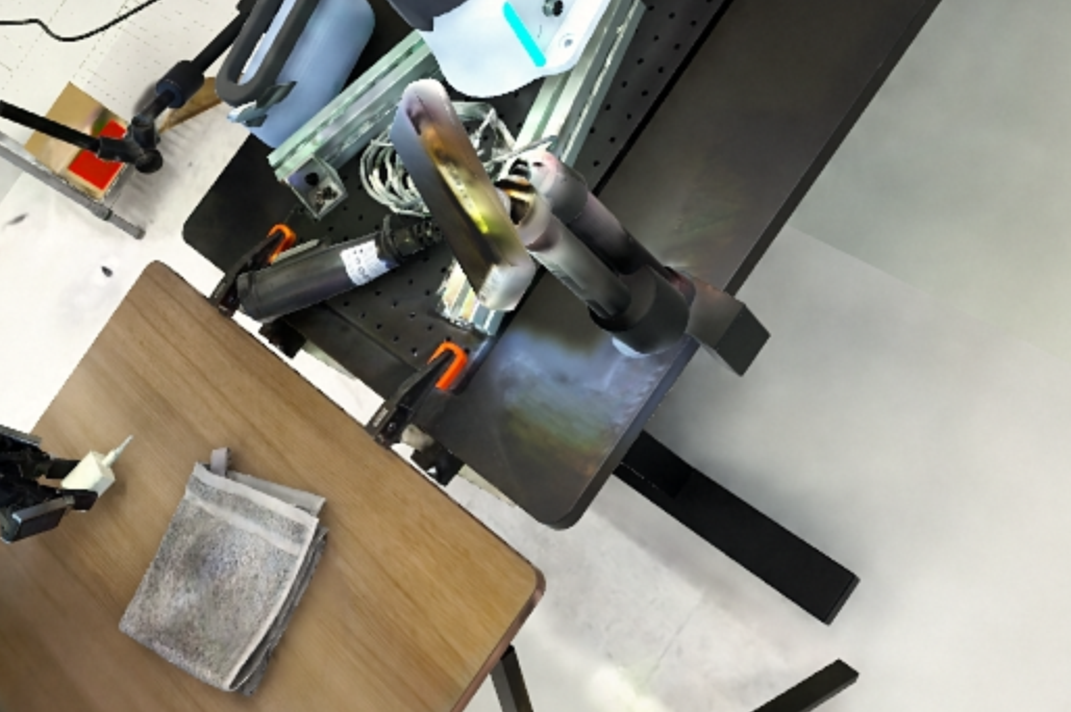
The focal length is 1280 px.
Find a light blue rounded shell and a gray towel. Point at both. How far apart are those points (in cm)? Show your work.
Light blue rounded shell: at (282, 71), depth ≈ 127.0 cm
Gray towel: at (240, 531), depth ≈ 116.0 cm
Difference in the image plane ≈ 43.9 cm
Depth difference = 127.0 - 116.0 = 11.0 cm
Straight-line distance = √(difference in the image plane² + depth difference²) = √(43.9² + 11.0²) = 45.3 cm
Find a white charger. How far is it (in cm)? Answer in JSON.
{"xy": [88, 475], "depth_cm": 127.0}
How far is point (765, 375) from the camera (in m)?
1.755
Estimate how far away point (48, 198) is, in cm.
277.7
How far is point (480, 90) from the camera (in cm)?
113.4
